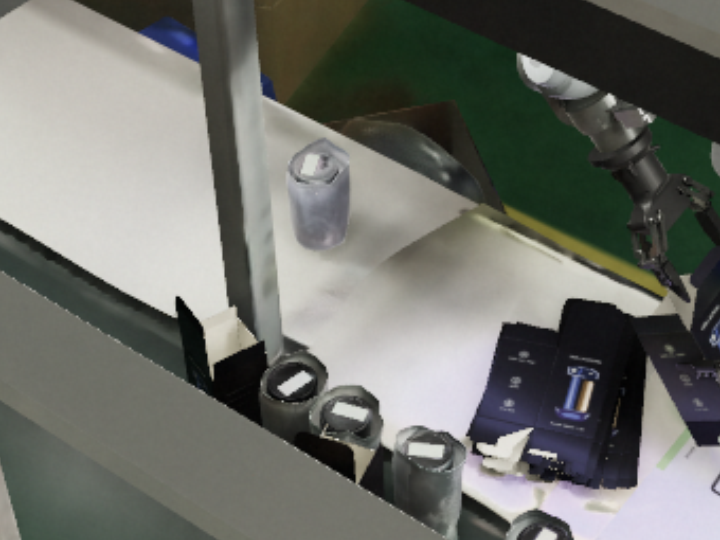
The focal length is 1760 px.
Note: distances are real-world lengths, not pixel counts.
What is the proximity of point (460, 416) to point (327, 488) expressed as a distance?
1014mm

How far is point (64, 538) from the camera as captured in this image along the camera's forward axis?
7.112 ft

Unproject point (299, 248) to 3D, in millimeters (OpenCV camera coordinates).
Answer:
(-84, -30, 2475)

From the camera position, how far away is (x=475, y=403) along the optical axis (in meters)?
2.266

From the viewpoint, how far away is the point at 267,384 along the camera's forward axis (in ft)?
7.099

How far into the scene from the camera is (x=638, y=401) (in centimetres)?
225.5

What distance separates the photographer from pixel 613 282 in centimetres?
241.0

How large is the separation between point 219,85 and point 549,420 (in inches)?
23.56

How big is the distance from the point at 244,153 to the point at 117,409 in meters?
0.785

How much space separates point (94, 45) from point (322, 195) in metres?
0.610

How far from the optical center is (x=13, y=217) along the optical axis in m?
2.537

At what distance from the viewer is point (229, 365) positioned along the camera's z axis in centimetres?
215.0

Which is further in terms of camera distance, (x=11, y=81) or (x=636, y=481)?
(x=11, y=81)

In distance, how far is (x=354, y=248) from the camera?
247.2 cm

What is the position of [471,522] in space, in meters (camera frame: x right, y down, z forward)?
(0.136, 0.309, 2.161)
